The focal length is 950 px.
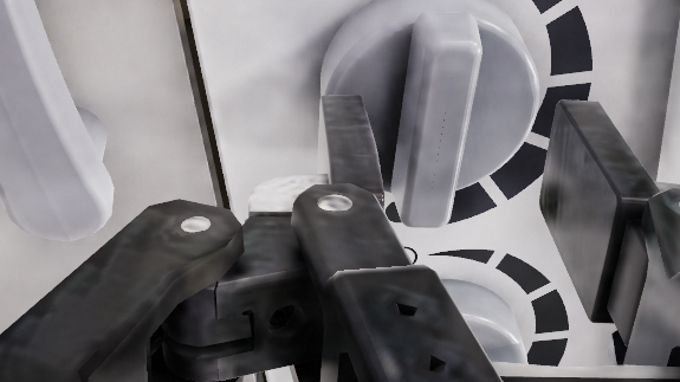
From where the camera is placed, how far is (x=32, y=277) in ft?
0.692

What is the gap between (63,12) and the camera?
174 mm

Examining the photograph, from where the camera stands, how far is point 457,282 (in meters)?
0.216

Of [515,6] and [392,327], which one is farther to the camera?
[515,6]

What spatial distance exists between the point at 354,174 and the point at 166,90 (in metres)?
0.062

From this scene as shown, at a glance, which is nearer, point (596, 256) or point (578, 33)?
point (596, 256)

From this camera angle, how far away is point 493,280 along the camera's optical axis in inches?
8.61

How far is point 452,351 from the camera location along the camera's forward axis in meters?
0.092

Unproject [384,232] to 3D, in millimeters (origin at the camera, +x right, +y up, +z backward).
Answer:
(6, -5, -118)

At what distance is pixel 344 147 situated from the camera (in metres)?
0.145

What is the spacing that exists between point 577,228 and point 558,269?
0.067 m

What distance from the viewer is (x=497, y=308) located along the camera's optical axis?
0.215 meters

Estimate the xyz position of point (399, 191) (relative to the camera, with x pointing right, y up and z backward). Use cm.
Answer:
(1.1, 0.0, -17.8)

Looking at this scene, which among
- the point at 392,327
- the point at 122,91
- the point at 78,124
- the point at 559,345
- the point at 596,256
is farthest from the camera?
the point at 559,345

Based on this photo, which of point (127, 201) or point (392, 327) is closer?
point (392, 327)

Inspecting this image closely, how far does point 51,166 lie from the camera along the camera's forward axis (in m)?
0.162

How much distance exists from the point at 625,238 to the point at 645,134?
67 millimetres

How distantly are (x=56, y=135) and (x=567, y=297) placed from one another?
0.125m

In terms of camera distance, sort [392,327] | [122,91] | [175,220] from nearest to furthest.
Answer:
[392,327], [175,220], [122,91]

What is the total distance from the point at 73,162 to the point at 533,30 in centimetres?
8.8

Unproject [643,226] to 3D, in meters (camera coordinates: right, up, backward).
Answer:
(0.040, -0.005, -0.129)

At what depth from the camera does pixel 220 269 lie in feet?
0.376

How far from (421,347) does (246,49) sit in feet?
0.327
